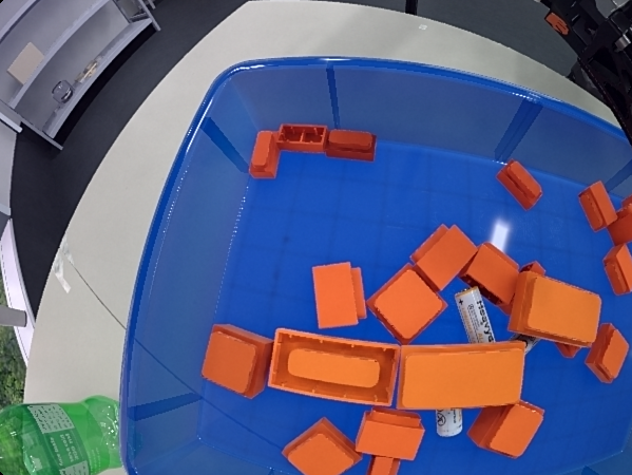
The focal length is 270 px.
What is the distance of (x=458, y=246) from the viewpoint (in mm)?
129

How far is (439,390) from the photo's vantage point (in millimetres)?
100

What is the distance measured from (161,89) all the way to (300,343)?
0.297 meters

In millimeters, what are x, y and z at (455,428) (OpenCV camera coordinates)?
(71, 98, 103)

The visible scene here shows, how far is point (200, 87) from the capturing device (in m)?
0.227

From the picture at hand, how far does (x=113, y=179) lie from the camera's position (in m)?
0.213

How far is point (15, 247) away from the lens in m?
0.733

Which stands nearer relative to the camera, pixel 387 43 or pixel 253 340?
pixel 253 340

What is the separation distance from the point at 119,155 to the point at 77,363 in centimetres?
20.9

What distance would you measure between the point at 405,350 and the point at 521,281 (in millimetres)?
71

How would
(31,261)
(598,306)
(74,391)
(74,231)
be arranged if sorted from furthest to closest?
(31,261), (74,231), (74,391), (598,306)

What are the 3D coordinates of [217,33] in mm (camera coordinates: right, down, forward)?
(-124, -256, 261)

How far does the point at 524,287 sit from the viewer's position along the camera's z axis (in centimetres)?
10.7

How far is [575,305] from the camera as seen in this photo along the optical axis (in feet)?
0.308

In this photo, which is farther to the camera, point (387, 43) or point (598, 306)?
point (387, 43)

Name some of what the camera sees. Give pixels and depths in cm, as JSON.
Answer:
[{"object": "long orange block", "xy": [565, 324], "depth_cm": 9.3}, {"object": "thin orange block", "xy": [360, 141], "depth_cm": 15.7}, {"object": "square orange block", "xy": [404, 301], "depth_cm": 12.7}]

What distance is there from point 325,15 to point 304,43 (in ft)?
0.214

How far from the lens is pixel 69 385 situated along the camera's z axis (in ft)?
0.524
